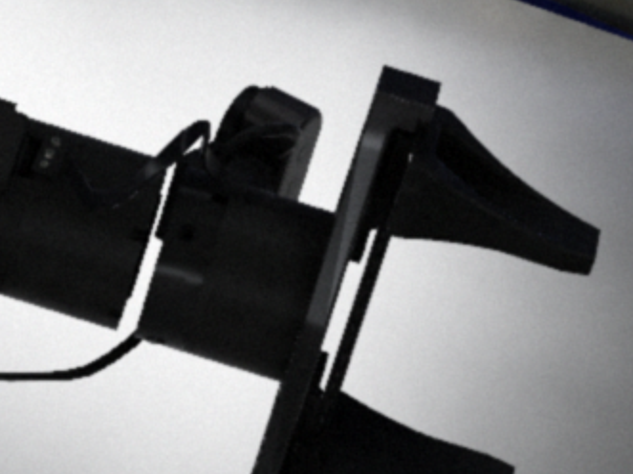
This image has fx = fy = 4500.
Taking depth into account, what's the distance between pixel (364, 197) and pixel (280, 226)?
about 0.1 ft

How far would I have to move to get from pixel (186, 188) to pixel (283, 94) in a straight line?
about 0.3 ft

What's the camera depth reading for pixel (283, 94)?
about 4.9 ft

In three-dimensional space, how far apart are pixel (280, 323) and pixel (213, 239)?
about 0.1 ft

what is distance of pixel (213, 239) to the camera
about 4.6 ft

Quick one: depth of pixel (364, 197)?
about 4.6 ft

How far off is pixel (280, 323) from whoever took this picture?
about 4.6 ft

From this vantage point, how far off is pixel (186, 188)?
about 4.6 ft

